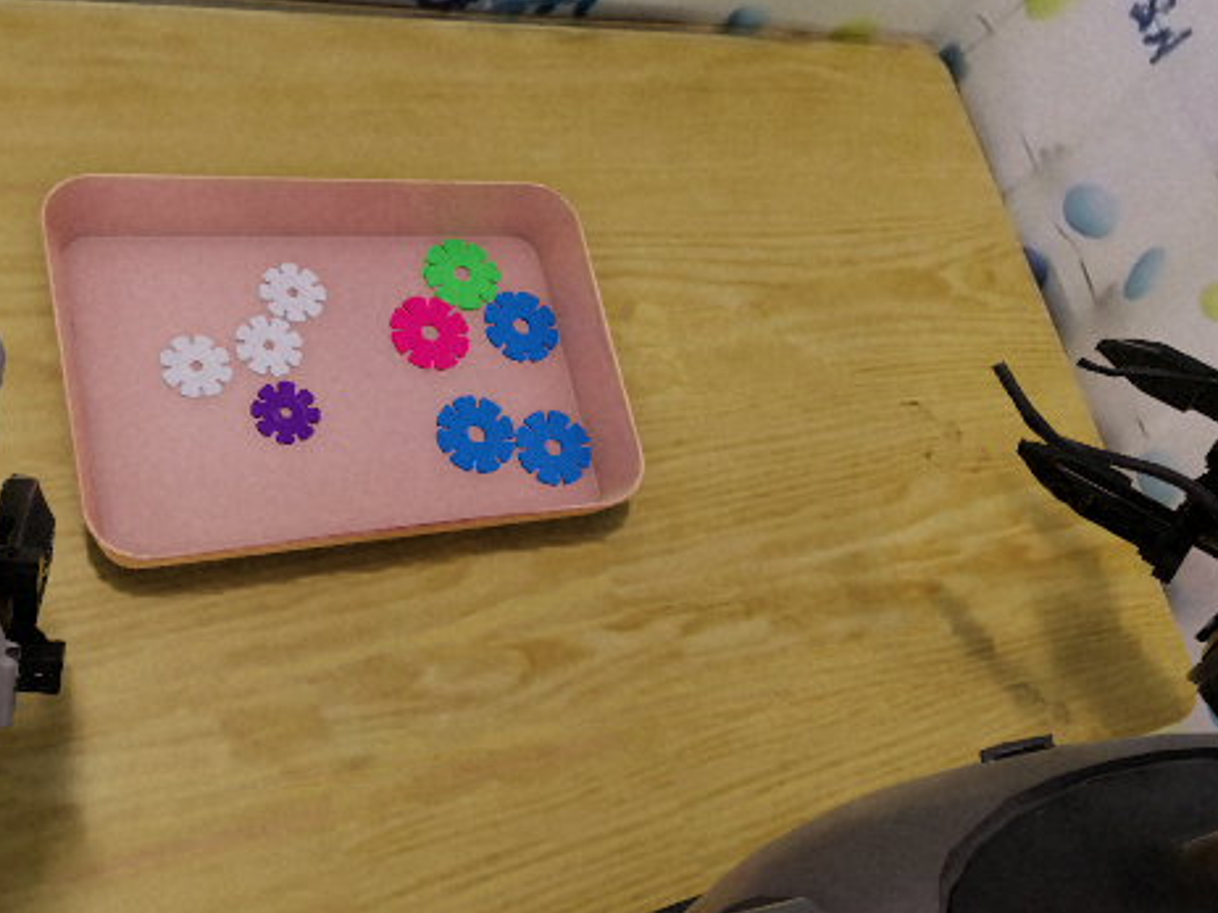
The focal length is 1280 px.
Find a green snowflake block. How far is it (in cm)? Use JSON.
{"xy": [448, 290], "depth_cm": 66.8}
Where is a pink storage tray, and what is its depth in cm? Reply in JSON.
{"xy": [159, 282], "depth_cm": 60.2}
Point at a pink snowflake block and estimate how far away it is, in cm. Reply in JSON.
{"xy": [409, 322], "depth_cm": 65.1}
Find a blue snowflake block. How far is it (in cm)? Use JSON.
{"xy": [564, 472], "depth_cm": 65.9}
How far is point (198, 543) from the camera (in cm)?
56.5
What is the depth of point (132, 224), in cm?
59.7
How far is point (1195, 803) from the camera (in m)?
0.309
